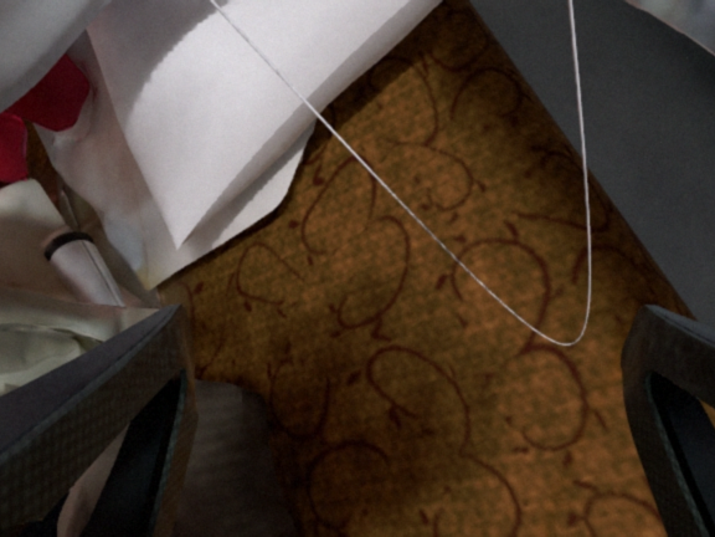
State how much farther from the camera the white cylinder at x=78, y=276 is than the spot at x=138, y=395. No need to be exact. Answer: 38 centimetres
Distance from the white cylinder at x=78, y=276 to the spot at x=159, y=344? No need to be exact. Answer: 43 centimetres
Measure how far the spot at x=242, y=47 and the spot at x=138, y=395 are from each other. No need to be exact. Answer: 24 centimetres
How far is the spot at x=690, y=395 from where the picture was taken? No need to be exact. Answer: 9 centimetres
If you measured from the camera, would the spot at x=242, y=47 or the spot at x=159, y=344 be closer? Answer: the spot at x=159, y=344
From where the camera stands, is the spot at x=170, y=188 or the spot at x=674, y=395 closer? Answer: the spot at x=674, y=395
